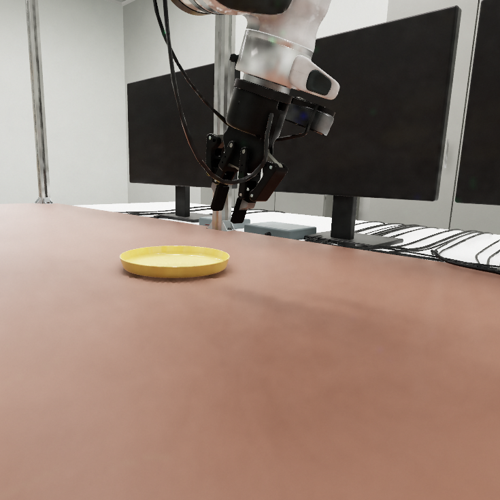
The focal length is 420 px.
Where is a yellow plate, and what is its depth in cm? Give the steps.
Position in the image: (194, 264)
Endpoints: (121, 261), (227, 261)
Size in pixels = 227 - 121 = 106 px
True size ~ 16.8 cm
Distance = focal length * true size / size in pixels = 420 * 16.8 / 106 = 66.6 cm
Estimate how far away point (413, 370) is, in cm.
35.2
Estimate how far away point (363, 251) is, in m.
0.911
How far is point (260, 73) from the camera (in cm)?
49.4
